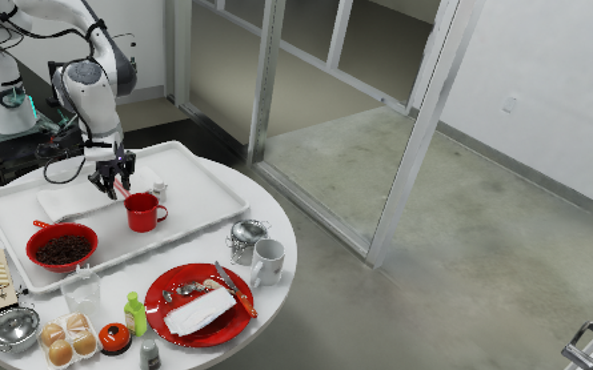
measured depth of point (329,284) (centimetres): 220.9
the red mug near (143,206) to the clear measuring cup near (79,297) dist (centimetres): 33.4
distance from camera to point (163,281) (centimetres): 108.3
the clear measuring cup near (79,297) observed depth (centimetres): 101.3
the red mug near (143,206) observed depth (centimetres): 127.2
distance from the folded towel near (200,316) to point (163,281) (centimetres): 15.6
